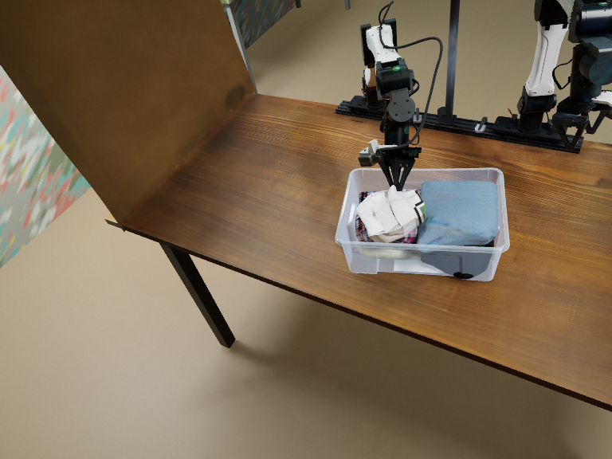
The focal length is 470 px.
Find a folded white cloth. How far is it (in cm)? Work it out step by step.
Location: (387, 222)
Edges: (365, 227), (421, 197)
Span in the image = √((421 - 365)² + (227 - 197)²) = 64 px
Physical span ≈ 14.7 cm
Depth = focal length × physical span / span in the image = 470 × 14.7 / 64 = 108.0 cm
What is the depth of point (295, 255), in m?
1.286
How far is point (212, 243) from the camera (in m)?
1.375
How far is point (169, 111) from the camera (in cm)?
160.1
